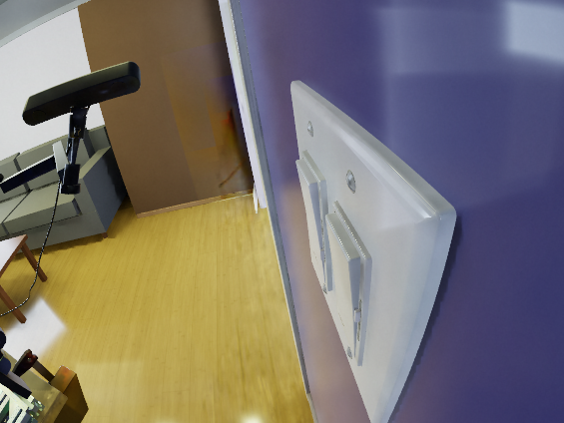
distance the light switch at (347, 269) to the switch plate at (397, 252) (centimetres)	3
the light switch at (347, 269) depth estimate (centimetres)	10
camera-to-switch plate at (397, 252) distance (centimetres)	7
range to point (326, 118) (centimetres)	10
depth of point (323, 38) (centimetres)	10
larger camera distance point (465, 108) or point (354, 246)	point (354, 246)
